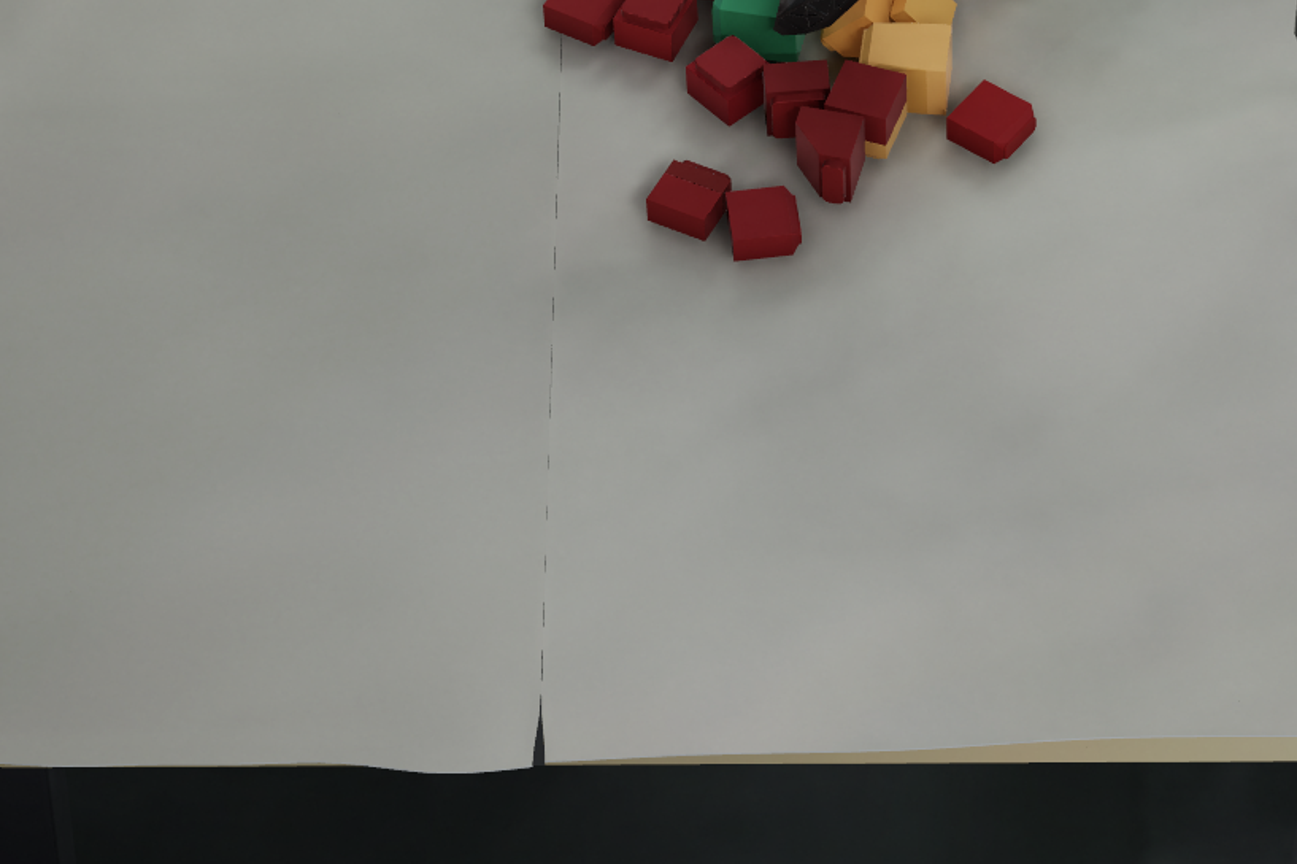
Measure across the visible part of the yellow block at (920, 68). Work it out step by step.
Real size ≈ 3.9 cm
Edge pixels: (871, 65), (950, 70)
Apparent size = √((950 - 871)² + (70 - 65)²) = 79 px
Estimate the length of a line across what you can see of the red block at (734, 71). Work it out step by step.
Real size ≈ 3.6 cm
Edge pixels: (706, 107), (752, 50)
Apparent size = √((752 - 706)² + (107 - 50)²) = 73 px
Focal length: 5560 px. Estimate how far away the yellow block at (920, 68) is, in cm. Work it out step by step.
Depth = focal length × real size / apparent size = 5560 × 3.9 / 79 = 274.5 cm
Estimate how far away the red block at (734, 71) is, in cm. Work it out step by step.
Depth = focal length × real size / apparent size = 5560 × 3.6 / 73 = 274.2 cm
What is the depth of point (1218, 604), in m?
2.520
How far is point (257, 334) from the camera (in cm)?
264.3
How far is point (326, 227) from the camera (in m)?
2.688
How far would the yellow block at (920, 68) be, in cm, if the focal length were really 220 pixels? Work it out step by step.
Depth = focal length × real size / apparent size = 220 × 3.9 / 79 = 10.9 cm
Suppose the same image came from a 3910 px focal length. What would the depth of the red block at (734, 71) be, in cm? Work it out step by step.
Depth = focal length × real size / apparent size = 3910 × 3.6 / 73 = 192.8 cm
